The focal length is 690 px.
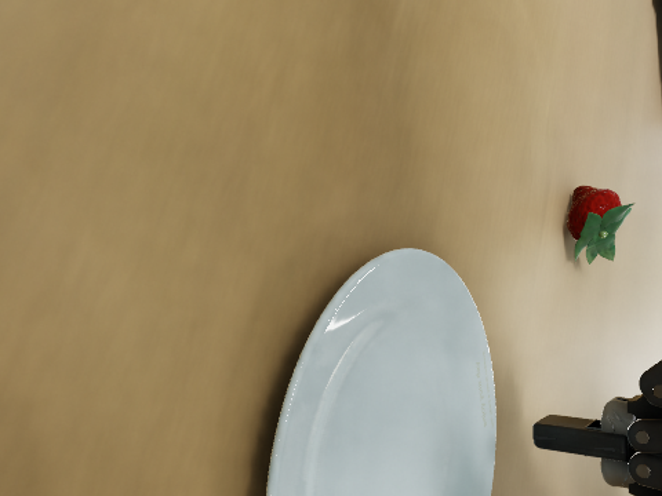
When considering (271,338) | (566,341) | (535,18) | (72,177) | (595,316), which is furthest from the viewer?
(595,316)

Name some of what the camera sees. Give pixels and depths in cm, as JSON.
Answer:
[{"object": "white plate", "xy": [349, 458], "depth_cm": 22.7}, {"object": "red strawberry", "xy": [606, 211], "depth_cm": 39.7}]

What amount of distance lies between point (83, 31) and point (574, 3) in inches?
14.32

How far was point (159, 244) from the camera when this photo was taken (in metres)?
0.170

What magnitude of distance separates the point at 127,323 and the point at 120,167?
3.6 cm

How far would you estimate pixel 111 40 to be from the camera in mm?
159

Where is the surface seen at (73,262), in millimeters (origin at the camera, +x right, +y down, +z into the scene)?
(-55, 3, 151)

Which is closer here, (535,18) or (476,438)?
(476,438)

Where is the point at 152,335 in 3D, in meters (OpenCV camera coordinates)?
(-0.042, 0.021, 0.168)

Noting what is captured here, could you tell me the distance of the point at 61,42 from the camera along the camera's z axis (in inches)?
5.90

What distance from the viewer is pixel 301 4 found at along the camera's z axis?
0.214 meters

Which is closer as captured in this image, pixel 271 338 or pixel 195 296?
pixel 195 296

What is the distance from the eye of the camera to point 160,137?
170 mm

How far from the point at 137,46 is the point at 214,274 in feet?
0.194

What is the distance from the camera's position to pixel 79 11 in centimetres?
15.3

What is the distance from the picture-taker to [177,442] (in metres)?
0.173

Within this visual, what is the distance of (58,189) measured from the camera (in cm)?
14.9

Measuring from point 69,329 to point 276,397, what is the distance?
71 millimetres
